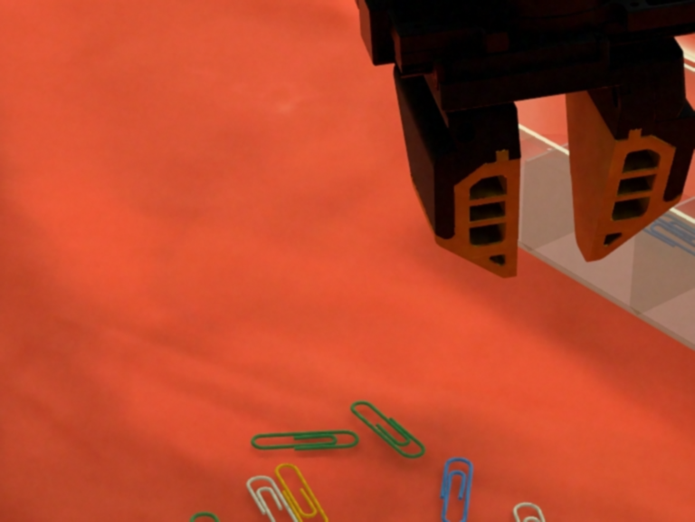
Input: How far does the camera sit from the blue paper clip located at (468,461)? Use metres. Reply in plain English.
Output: It's roughly 0.727 metres from the lens.
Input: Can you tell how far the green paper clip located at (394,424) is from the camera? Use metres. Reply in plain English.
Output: Around 0.742 metres.
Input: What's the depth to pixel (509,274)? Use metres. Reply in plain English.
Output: I'd say 0.698 metres.
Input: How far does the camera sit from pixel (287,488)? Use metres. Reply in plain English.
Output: Its depth is about 0.712 metres.
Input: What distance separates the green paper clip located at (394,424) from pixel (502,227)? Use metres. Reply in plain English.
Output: approx 0.093 metres
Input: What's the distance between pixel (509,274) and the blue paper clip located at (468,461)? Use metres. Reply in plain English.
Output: Somewhere around 0.067 metres.
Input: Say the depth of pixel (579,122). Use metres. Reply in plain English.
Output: It's 0.692 metres away.
